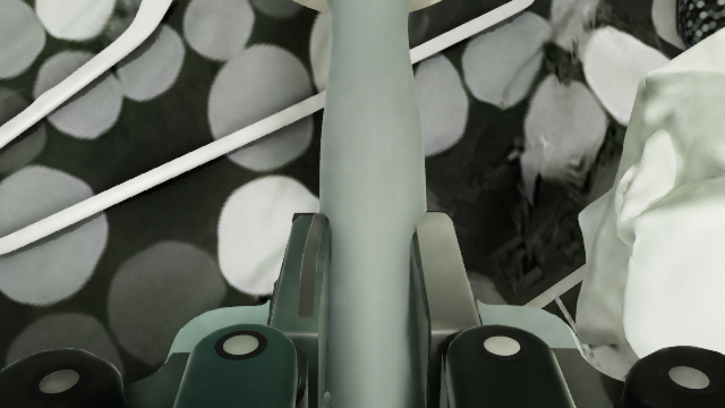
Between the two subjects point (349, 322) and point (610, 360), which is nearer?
point (349, 322)

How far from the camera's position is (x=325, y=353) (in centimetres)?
10.6

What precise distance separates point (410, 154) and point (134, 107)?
1.266ft

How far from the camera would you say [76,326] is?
1.455 ft

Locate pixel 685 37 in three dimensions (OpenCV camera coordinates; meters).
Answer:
(0.263, -0.135, 0.556)

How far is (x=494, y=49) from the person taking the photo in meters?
0.53

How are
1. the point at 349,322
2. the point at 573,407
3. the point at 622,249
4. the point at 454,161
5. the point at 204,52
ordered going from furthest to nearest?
the point at 454,161 > the point at 204,52 > the point at 622,249 > the point at 349,322 > the point at 573,407

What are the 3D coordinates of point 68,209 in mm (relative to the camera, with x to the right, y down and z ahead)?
(-187, 3, 435)

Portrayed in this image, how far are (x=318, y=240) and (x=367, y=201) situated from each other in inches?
0.43

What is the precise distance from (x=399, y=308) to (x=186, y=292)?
0.38 m

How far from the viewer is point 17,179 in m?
0.44

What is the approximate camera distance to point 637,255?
165 mm

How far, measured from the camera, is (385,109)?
118mm

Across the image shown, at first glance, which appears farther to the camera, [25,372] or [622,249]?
[622,249]

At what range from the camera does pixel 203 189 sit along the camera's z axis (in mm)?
468

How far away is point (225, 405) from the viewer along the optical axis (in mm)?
66

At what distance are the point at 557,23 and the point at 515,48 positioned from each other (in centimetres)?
3.9
